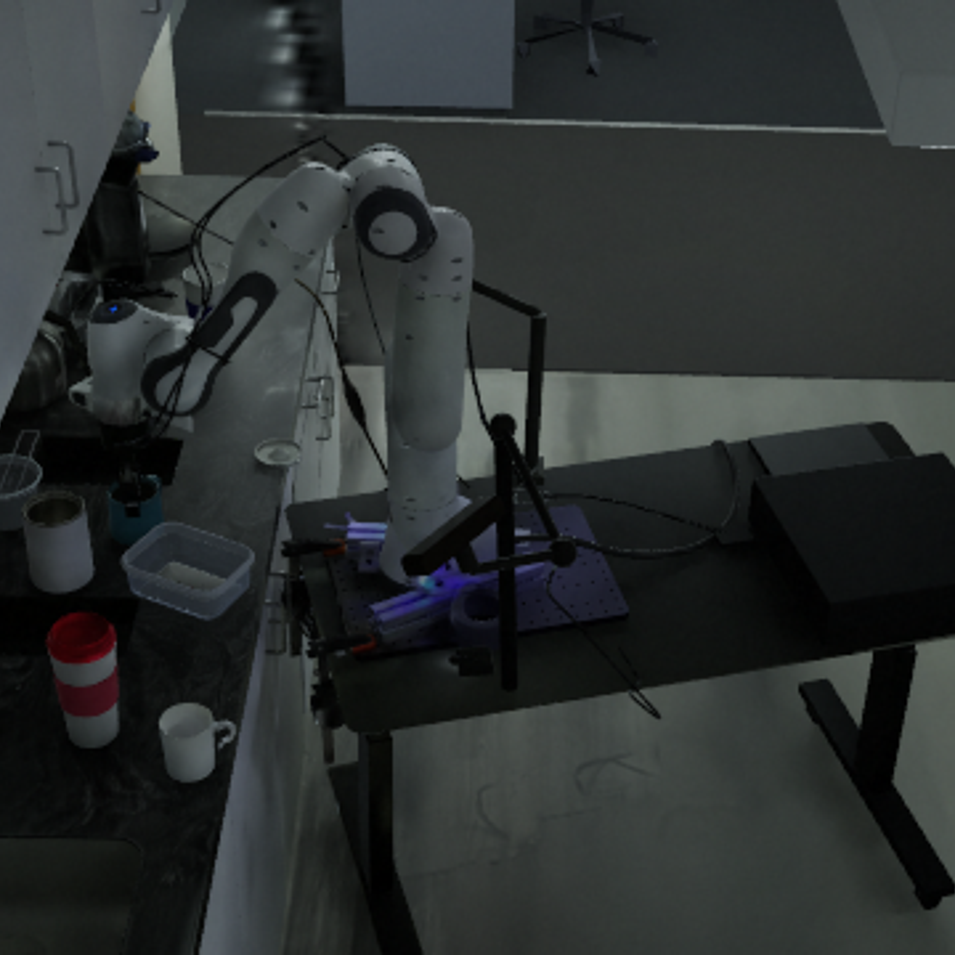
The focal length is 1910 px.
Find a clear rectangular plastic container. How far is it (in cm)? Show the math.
Position in the image: (189, 563)
Opposite edges: (127, 549), (246, 589)
Apparent size = sqrt((246 - 127)**2 + (589 - 549)**2) = 126 px
Actual size ~ 19.2 cm
Distance = focal length * actual size / apparent size = 1910 * 19.2 / 126 = 291.0 cm
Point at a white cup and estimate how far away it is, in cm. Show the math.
Position in the image: (192, 754)
Opposite edges: (167, 773), (208, 708)
Apparent size = sqrt((208 - 167)**2 + (773 - 708)**2) = 77 px
Actual size ~ 10.3 cm
Distance = focal length * actual size / apparent size = 1910 * 10.3 / 77 = 255.5 cm
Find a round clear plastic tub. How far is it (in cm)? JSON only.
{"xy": [1, 513], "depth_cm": 302.4}
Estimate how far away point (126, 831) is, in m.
2.512
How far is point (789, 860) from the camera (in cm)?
369.2
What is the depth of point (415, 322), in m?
2.813
